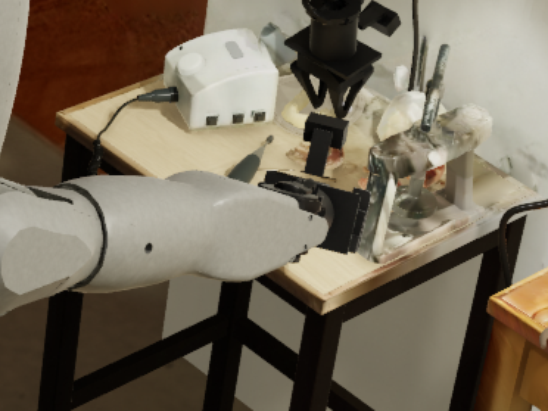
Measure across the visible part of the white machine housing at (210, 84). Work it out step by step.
True size ≈ 17.2 cm
Edge pixels: (138, 97), (278, 72)
Apparent size = √((278 − 138)² + (97 − 72)²) = 142 px
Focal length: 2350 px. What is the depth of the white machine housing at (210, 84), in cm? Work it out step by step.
Distance from the camera = focal length × true size ÷ apparent size = 2350 × 17.2 ÷ 142 = 284.6 cm
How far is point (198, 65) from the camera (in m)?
2.849
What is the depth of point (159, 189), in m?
2.140
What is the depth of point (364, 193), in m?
2.488
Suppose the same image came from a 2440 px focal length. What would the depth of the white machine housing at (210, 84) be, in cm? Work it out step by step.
Distance from the camera = focal length × true size ÷ apparent size = 2440 × 17.2 ÷ 142 = 295.5 cm
